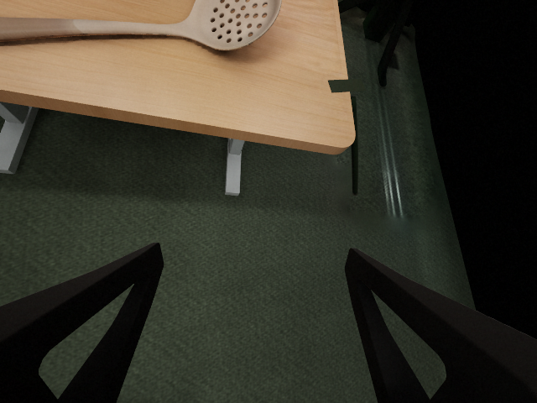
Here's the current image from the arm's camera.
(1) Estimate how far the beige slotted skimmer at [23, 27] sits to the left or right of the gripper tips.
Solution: Left: 8.0 in.
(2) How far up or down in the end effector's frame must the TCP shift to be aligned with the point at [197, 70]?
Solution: Up: 3.1 in.
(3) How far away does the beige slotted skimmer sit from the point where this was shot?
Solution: 8.1 in.
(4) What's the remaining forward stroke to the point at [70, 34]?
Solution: 7.1 in.
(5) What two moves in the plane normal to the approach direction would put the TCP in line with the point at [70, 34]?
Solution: Left: 6.9 in, then up: 4.3 in.
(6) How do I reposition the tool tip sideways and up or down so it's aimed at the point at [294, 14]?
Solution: Right: 1.8 in, then up: 5.8 in.
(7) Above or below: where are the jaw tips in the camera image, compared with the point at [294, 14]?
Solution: Below.
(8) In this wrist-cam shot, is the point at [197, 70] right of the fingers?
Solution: No.
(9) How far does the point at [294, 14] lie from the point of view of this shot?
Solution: 13.1 in.
